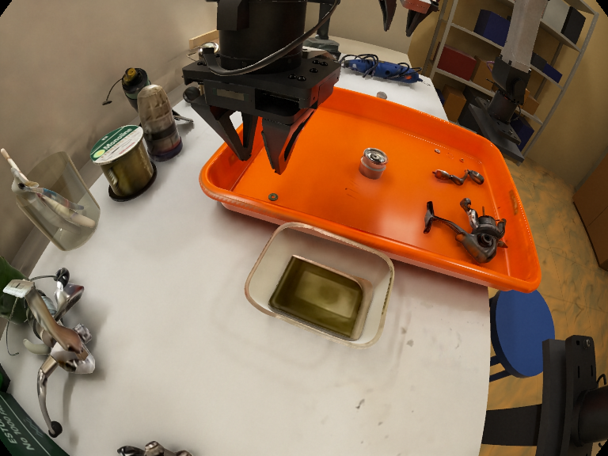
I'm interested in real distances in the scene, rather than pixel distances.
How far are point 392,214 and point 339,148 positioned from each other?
0.427ft

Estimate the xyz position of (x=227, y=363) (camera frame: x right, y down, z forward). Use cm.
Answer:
(-6.2, 11.1, 18.1)

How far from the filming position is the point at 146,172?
274mm

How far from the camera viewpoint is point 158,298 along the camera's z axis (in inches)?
8.11

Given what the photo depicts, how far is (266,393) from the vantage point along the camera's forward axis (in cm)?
17.0

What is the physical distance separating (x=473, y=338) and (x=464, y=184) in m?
0.238

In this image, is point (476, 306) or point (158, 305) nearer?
point (158, 305)

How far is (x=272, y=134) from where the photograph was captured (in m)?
0.162

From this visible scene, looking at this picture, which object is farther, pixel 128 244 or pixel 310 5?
pixel 310 5

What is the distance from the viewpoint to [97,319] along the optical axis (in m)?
0.181

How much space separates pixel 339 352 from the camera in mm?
195

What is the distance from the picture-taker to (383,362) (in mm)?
192

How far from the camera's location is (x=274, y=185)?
29.7 cm

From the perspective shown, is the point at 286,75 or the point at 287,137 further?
the point at 287,137

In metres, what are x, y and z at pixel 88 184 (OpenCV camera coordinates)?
(-0.328, -0.067, 0.286)

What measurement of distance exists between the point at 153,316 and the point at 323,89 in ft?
0.754

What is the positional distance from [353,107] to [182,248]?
0.353 meters
